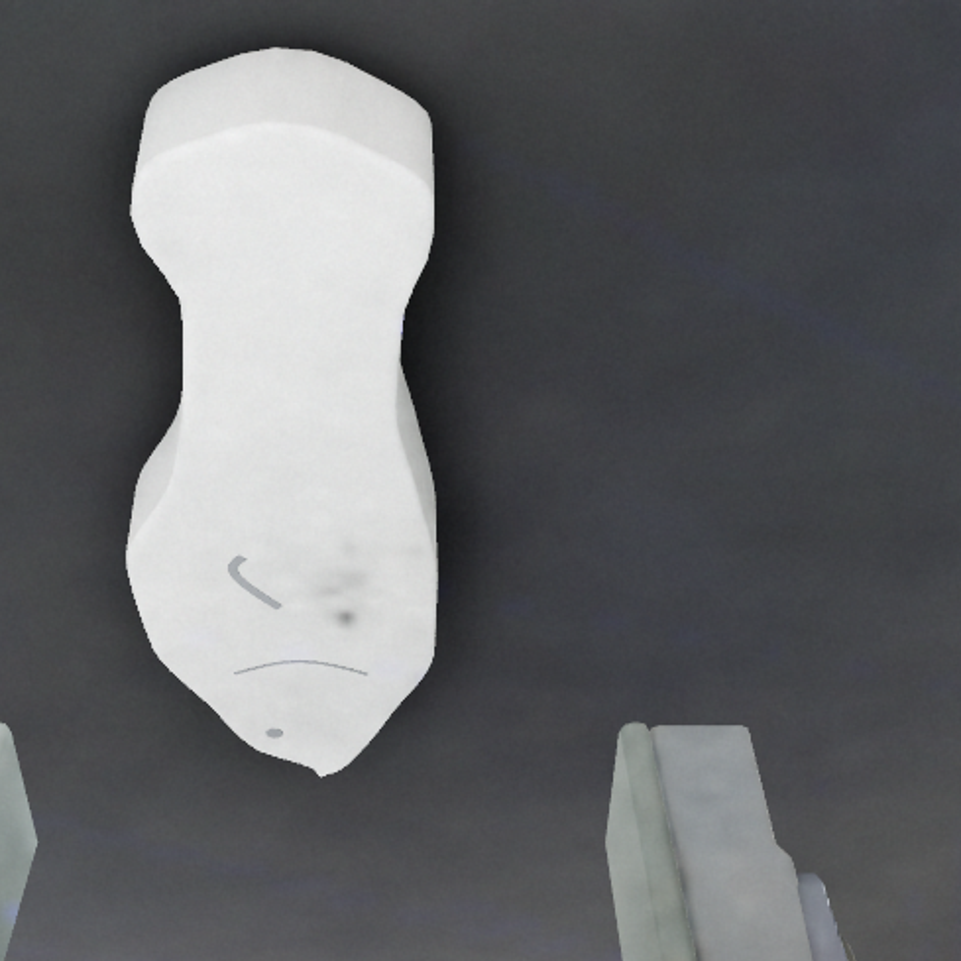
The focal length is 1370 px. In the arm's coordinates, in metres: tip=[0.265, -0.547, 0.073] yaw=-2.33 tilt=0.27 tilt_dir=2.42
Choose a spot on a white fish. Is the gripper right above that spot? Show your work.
White fish: at (315, 594)
Spot straight below the gripper: (326, 561)
Gap right in the picture ≈ -0.002 m
Gap up in the picture ≈ -0.006 m
Picture right, in the arm's axes = (cos(yaw), sin(yaw)) = (cos(-2.33), sin(-2.33)) = (-0.688, -0.725)
Picture up, in the arm's axes = (-sin(yaw), cos(yaw)) = (0.725, -0.688)
Move = gap right × picture right + gap up × picture up = -0.002 × (-0.688, -0.725) + (-0.006) × (0.725, -0.688) = (-0.003, 0.006) m
Goal = tip + move = (0.265, -0.547) + (-0.003, 0.006) = (0.262, -0.541) m
Distance to move = √((-0.003)² + 0.006²) = 0.007 m
Lined up (within 0.02 m)? 0.007 < 0.02, so yes
